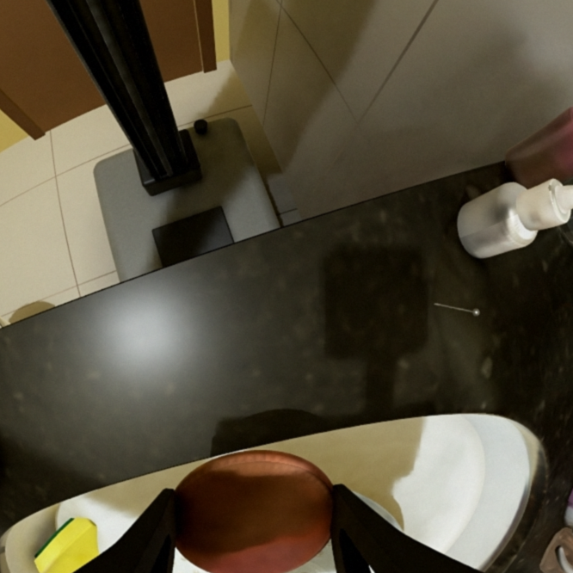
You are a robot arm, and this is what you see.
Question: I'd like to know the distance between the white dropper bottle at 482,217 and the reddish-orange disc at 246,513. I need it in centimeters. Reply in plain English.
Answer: The distance from the white dropper bottle at 482,217 to the reddish-orange disc at 246,513 is 15.1 centimeters.

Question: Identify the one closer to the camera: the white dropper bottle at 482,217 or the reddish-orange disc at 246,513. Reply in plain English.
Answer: When the white dropper bottle at 482,217 and the reddish-orange disc at 246,513 are compared by distance to the camera, the closer is the reddish-orange disc.

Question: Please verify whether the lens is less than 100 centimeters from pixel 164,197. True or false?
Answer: true

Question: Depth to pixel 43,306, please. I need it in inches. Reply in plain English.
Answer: From the lens, pixel 43,306 is about 35.4 inches away.

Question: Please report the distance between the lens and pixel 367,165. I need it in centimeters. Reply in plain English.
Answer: Pixel 367,165 has a depth from the camera of 54.6 centimeters.

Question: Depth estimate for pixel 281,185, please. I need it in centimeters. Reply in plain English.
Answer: The range from the camera to pixel 281,185 is 106.5 centimeters.

